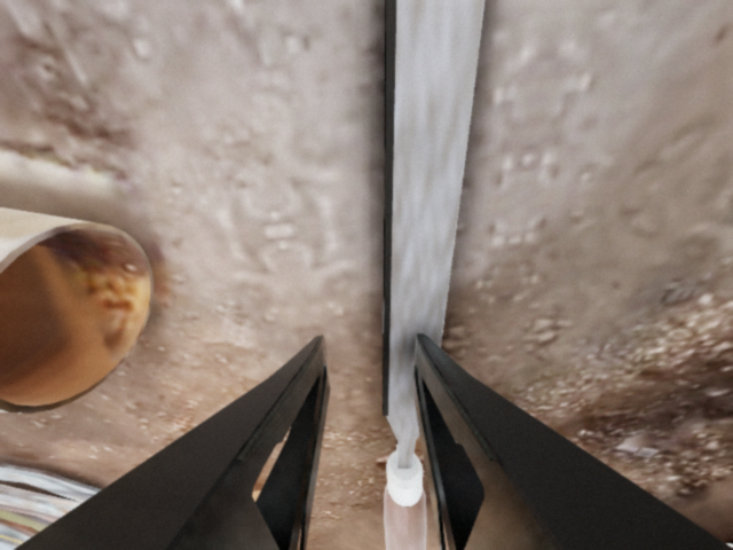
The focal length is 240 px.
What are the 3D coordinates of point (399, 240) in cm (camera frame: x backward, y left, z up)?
(-8.2, -1.1, 1.2)

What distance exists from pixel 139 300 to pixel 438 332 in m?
0.121

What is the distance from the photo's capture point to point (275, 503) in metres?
0.068

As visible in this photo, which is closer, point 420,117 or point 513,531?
point 513,531

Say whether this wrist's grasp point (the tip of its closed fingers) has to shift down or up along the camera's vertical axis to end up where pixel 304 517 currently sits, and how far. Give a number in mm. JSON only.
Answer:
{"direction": "down", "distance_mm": 37}

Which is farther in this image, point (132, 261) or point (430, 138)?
point (132, 261)

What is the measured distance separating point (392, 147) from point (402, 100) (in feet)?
0.038

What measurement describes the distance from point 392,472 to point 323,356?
0.096 metres

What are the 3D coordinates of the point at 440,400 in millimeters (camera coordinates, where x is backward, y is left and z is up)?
(-62, -19, -33)

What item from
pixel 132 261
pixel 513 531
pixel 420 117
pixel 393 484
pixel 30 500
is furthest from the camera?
pixel 30 500

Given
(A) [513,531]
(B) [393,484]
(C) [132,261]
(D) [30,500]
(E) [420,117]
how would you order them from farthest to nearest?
(D) [30,500], (B) [393,484], (C) [132,261], (E) [420,117], (A) [513,531]

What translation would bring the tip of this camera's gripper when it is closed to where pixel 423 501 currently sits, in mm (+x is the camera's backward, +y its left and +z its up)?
(-42, -33, -104)

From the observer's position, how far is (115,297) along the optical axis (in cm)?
9.4

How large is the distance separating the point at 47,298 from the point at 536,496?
156 millimetres

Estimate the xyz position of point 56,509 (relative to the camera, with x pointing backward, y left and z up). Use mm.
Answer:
(-170, 221, -167)

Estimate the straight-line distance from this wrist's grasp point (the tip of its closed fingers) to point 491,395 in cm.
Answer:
5.3

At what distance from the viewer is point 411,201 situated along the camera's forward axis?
76 mm

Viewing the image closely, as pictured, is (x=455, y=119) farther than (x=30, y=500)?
No

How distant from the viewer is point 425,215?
0.257ft

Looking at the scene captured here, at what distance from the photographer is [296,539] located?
6.6 centimetres

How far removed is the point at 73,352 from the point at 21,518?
0.256 meters

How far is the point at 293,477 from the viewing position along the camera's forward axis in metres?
0.072

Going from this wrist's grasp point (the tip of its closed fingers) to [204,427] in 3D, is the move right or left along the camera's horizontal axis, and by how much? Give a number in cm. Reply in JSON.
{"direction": "left", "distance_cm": 3.3}

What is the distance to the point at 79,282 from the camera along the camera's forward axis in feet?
0.301

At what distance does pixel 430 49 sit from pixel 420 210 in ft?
0.132

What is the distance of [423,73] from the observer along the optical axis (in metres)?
0.063

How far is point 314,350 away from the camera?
85 millimetres
